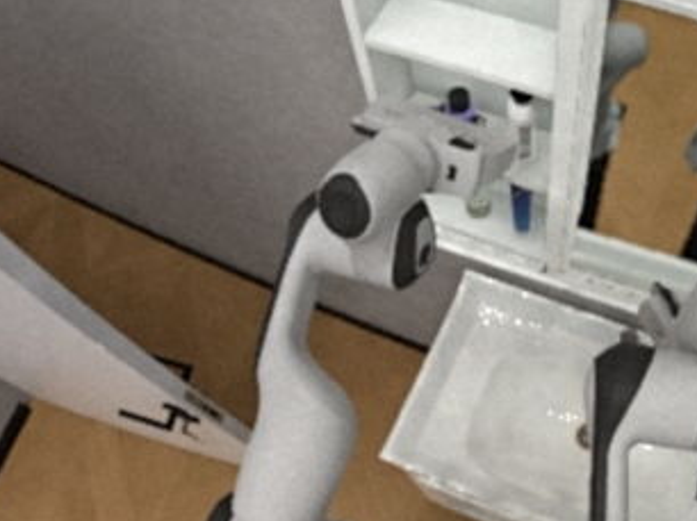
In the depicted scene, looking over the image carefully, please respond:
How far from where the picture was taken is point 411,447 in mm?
1551

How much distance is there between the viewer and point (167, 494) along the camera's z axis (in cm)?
237.9

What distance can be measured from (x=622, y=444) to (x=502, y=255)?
2.030 ft

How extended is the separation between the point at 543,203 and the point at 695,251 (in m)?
0.340

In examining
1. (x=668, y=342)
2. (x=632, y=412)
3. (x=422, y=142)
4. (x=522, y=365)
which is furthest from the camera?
(x=522, y=365)

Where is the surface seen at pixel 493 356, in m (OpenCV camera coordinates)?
(0.322, 0.217, 1.611)

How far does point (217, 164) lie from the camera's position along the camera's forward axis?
1827 mm

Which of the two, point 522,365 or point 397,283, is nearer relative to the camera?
point 397,283

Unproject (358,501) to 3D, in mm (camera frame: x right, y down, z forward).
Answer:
(18, 768, 2246)

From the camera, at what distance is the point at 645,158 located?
2.623ft

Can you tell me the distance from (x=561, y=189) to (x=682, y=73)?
0.977 ft

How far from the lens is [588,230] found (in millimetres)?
1004

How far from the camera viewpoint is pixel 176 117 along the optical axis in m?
1.687

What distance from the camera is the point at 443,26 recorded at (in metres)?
0.871

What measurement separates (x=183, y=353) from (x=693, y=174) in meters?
2.127

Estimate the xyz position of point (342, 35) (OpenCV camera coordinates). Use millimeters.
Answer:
(-13, -344, 1085)

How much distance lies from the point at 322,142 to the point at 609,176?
2.285 feet

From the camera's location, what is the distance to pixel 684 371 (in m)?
0.618

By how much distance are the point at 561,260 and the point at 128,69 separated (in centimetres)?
105.5

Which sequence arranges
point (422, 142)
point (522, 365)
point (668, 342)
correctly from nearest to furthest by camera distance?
point (668, 342) < point (422, 142) < point (522, 365)

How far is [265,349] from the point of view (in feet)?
2.733

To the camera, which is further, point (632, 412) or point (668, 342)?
point (668, 342)
